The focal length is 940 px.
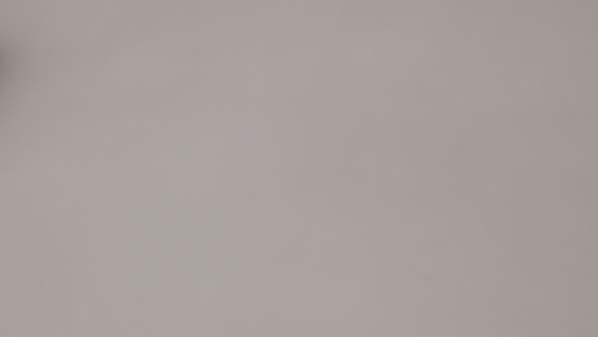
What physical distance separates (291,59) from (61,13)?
12.7 cm

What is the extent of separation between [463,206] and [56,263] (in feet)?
0.494

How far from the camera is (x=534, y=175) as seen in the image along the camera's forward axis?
12.79 inches

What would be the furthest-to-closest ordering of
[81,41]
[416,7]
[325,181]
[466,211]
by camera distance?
1. [81,41]
2. [416,7]
3. [325,181]
4. [466,211]

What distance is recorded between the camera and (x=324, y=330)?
30.3cm

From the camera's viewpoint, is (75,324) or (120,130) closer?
(75,324)

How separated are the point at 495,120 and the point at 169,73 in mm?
140

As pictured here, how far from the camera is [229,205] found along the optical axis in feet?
1.134

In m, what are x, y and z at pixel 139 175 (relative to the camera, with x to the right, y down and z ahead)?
(-0.062, 0.003, 0.365)

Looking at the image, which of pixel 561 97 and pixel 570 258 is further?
pixel 561 97

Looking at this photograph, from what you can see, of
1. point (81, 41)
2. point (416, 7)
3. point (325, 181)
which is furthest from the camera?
point (81, 41)

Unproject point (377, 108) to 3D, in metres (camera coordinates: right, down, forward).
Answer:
(0.030, -0.023, 0.360)

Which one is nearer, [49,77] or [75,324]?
[75,324]

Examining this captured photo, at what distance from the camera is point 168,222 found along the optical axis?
0.347m

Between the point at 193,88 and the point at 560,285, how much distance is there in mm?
172

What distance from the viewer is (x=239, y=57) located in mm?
396

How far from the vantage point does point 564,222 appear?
31.0 centimetres

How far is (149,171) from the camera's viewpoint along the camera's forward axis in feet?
1.199

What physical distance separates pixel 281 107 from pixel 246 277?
0.080m

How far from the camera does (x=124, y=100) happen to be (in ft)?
1.296

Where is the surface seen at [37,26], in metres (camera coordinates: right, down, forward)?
(-0.124, -0.068, 0.442)

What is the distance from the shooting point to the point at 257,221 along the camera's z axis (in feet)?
1.109

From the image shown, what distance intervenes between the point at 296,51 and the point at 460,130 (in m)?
0.083
